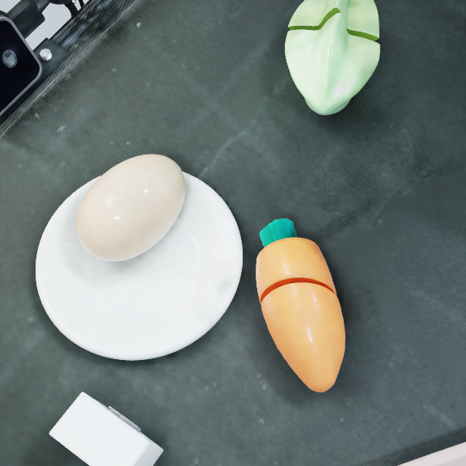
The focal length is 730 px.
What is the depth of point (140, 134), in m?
0.392
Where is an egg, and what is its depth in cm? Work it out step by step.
Position in the image: (128, 209)
Endpoints: (87, 250), (175, 162)
Apparent size = √((175 - 87)² + (250 - 162)²) = 124 px
Physical size ≈ 5.8 cm
Depth = focal length · physical size / apparent size = 730 · 5.8 / 124 = 34.1 cm
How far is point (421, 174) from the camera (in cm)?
38.7
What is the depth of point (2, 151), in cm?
38.6
